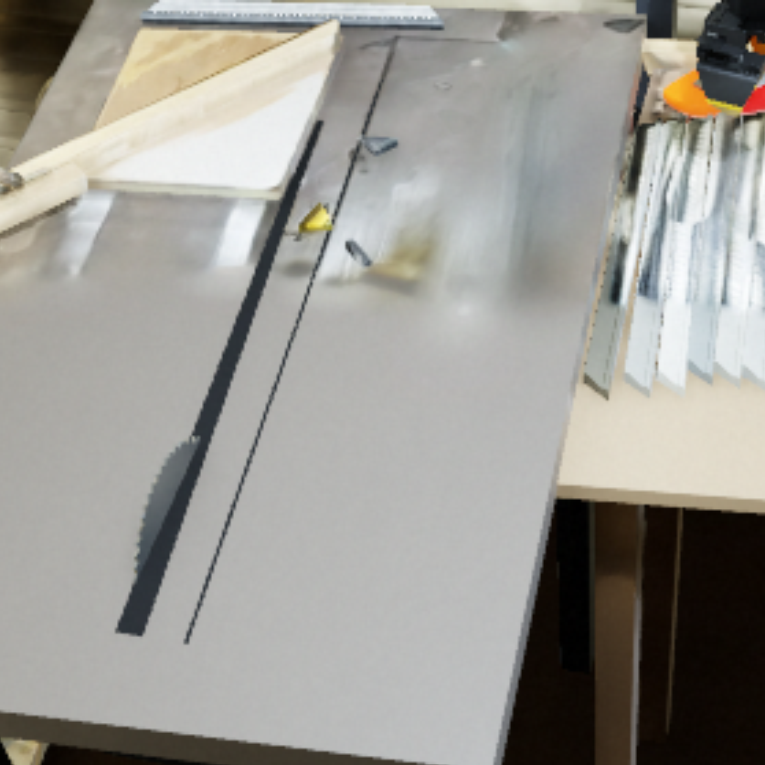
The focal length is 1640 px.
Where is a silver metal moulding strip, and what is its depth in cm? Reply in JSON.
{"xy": [371, 15], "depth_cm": 177.8}
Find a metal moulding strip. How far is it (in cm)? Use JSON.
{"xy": [626, 242], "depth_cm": 156.9}
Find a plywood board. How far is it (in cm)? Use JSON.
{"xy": [264, 111], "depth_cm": 167.9}
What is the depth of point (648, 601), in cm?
208.9
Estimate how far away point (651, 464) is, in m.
1.41
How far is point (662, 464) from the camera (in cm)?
140.9
